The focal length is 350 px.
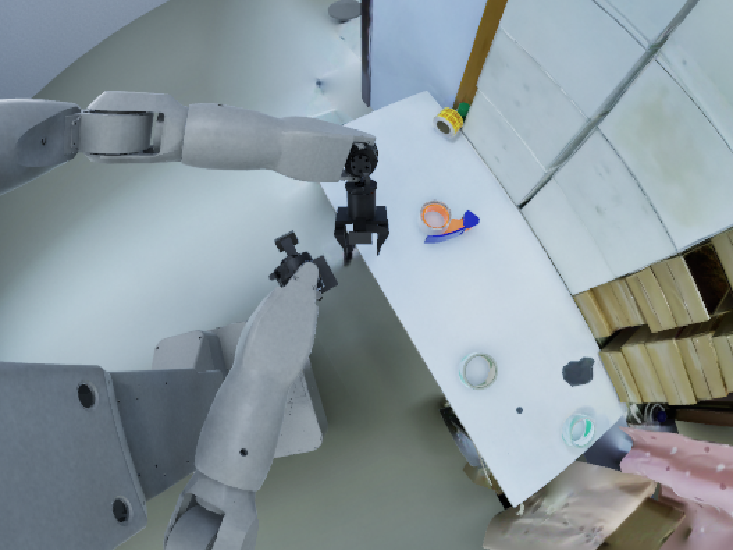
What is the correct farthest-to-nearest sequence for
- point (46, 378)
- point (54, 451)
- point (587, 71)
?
point (587, 71)
point (46, 378)
point (54, 451)

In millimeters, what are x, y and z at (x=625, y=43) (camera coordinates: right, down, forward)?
(394, -358, 342)

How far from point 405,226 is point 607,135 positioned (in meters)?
0.55

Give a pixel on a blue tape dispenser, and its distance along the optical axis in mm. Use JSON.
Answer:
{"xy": [473, 220], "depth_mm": 847}

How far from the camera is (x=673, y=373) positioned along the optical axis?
1.788 feet

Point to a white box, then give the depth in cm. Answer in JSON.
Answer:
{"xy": [718, 80], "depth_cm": 23.4}

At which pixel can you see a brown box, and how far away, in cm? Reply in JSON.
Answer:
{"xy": [672, 276], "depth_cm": 48.5}

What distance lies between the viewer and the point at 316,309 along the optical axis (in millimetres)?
489

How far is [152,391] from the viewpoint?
17.60 inches

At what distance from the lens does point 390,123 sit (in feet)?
3.19

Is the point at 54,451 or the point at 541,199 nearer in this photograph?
the point at 54,451

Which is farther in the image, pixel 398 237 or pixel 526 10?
pixel 398 237

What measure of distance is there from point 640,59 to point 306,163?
0.57 metres

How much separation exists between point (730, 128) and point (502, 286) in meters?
0.67

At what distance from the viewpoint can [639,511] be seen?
0.65m

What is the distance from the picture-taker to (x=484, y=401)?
2.635 feet

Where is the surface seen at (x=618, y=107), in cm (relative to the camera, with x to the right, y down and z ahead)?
(43.2, -28.9, 43.8)

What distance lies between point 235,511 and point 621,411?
1.02 metres

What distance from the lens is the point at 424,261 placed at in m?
0.88

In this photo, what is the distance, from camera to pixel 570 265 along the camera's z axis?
2.640ft
